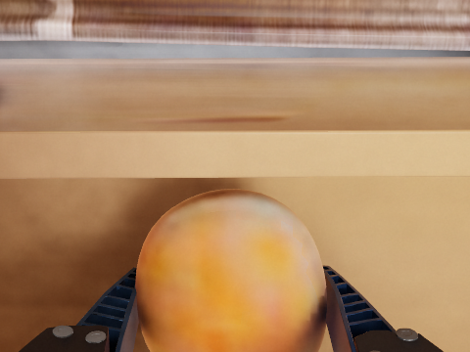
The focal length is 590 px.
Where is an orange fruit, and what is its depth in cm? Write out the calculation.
Position in the image: (254, 314)
Edges: (136, 290), (326, 290)
Apparent size = 326 - 136 = 190 px
Real size ≈ 5.6 cm
Distance = focal length · real size / apparent size = 590 · 5.6 / 190 = 17.4 cm
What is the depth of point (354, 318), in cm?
16.2
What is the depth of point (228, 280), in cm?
16.0
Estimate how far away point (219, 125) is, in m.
0.142
